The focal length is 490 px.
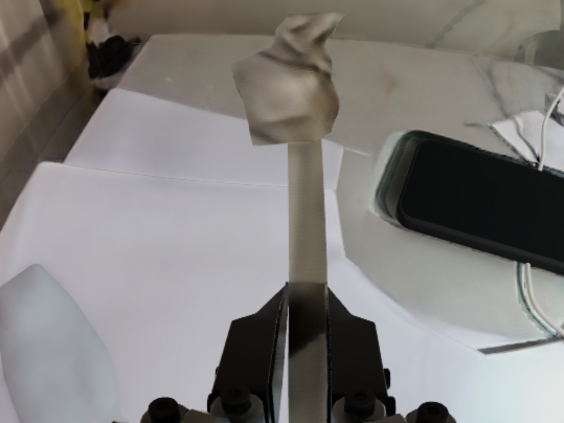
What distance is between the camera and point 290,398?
127 millimetres

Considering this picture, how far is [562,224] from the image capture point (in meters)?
0.287

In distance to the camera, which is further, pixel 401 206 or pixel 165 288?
pixel 401 206

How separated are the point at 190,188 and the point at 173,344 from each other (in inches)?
4.51

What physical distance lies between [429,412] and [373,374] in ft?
0.060

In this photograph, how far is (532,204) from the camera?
299mm

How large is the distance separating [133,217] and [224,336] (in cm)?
11.2

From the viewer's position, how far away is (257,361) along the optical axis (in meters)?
0.100

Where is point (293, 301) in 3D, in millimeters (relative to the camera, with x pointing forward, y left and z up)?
(146, -3, -27)

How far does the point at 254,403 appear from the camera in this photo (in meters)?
0.086

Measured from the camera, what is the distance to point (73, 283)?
0.283 m

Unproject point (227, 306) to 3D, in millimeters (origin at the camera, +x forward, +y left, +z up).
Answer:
(260, 30, -51)

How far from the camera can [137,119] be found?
0.394 meters

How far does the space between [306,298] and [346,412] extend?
65mm

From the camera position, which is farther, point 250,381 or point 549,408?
point 549,408

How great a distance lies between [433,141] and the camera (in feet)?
1.115

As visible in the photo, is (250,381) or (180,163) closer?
(250,381)
